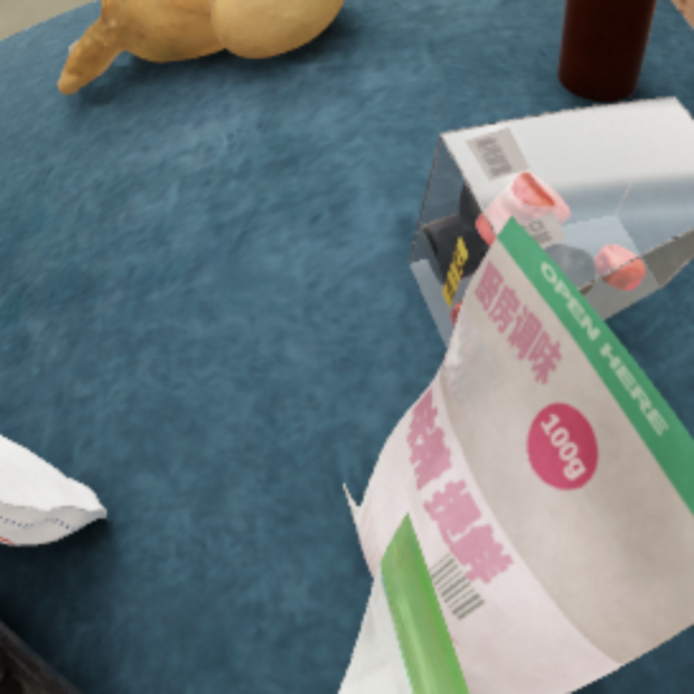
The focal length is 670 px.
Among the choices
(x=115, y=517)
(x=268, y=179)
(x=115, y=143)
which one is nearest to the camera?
(x=115, y=517)

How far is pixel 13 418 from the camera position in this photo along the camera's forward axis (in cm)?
33.8

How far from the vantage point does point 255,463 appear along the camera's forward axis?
292mm

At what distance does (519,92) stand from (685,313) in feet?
0.635

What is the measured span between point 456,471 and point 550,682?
2.67 inches

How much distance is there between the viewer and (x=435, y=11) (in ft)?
1.568

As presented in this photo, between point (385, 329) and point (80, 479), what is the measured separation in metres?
0.165

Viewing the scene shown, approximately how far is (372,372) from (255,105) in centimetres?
23.6

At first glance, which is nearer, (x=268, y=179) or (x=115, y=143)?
(x=268, y=179)

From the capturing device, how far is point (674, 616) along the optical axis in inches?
5.09

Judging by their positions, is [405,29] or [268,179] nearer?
[268,179]

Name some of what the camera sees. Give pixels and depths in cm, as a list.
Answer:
- white sugar bag [19,502]: 23.3 cm

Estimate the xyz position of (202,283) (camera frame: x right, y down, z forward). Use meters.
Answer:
(-0.079, -0.036, 0.357)

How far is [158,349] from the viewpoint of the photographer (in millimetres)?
339

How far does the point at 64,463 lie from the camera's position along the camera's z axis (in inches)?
12.38

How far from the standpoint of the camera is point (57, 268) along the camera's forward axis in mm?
392

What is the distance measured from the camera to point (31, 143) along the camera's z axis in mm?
482

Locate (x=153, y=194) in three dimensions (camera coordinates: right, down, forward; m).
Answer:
(-0.124, -0.098, 0.408)
